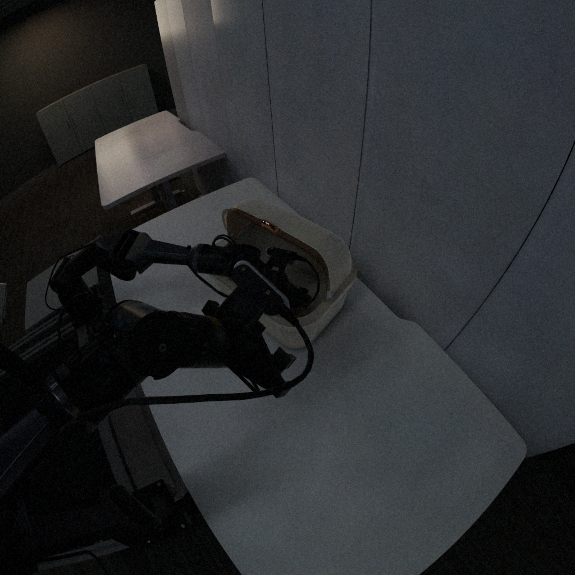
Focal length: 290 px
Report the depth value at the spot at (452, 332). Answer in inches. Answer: 24.1 inches
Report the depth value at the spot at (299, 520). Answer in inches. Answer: 17.8 inches
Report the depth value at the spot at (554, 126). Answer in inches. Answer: 8.8 inches
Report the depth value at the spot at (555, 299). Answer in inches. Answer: 13.2 inches
